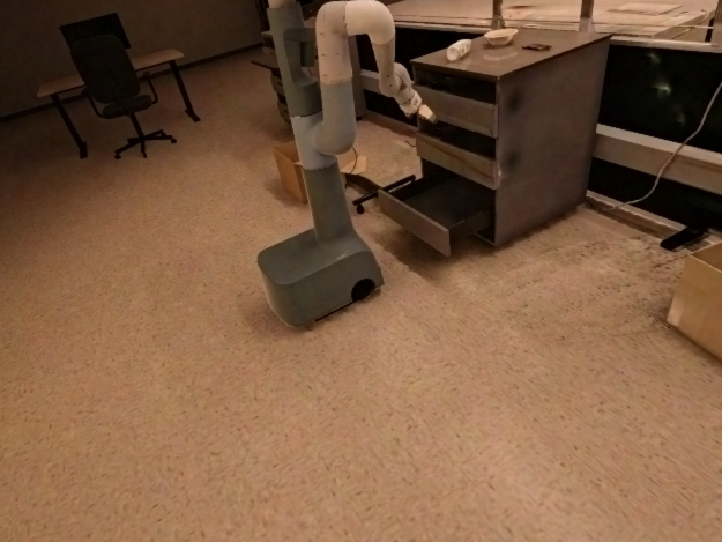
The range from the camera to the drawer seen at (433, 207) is two hundred forty-three centimetres.
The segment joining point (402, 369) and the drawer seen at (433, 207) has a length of ninety-eight centimetres.
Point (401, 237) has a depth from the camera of two hundred fifty-seven centimetres.
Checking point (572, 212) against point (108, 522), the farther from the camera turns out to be point (572, 212).
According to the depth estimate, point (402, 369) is one hundred eighty centimetres from the camera.
